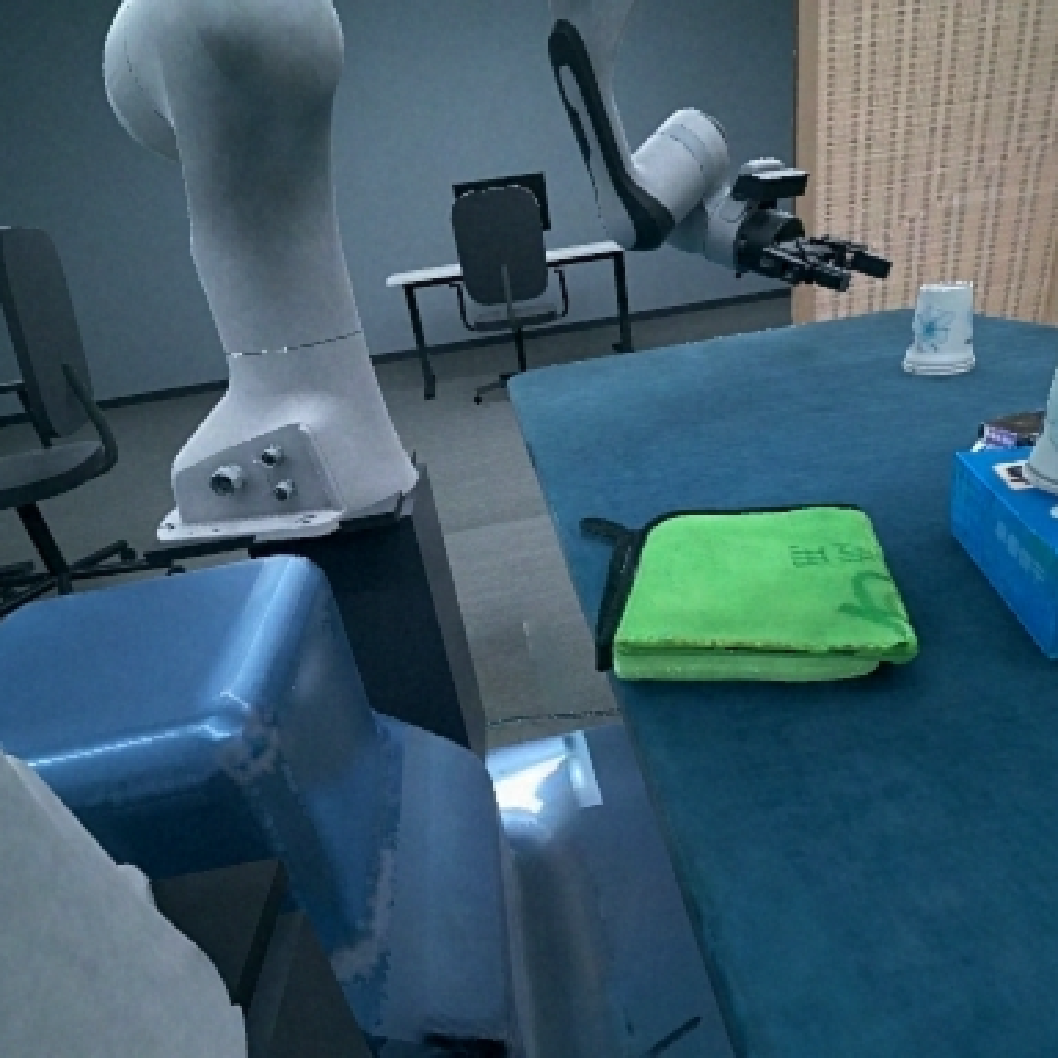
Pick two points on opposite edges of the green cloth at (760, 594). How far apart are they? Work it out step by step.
Actual size ≈ 14.7 cm
Opposite edges: (600, 602), (898, 588)
Size in pixels = √((898 − 600)² + (602 − 588)²) = 298 px
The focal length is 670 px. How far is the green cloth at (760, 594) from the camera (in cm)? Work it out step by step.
Distance from the camera = focal length × actual size / size in pixels = 670 × 14.7 / 298 = 33.1 cm
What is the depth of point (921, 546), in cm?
40.3
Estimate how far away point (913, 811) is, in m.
0.239
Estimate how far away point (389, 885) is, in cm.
42.0
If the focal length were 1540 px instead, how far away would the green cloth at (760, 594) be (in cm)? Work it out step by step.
Distance from the camera = focal length × actual size / size in pixels = 1540 × 14.7 / 298 = 76.0 cm
